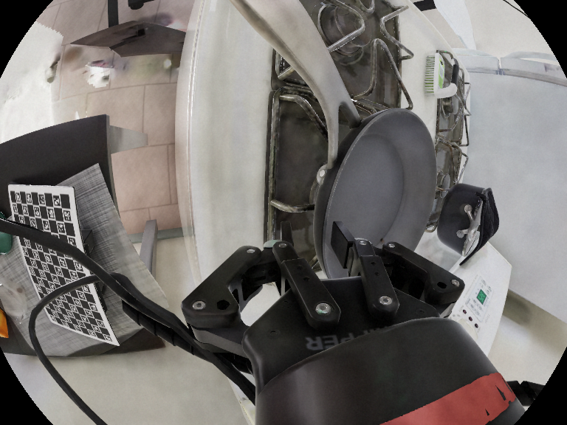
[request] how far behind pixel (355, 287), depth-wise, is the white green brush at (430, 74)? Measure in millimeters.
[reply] 194
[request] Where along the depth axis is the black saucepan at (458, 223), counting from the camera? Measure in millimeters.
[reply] 349
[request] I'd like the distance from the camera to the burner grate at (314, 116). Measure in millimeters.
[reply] 175
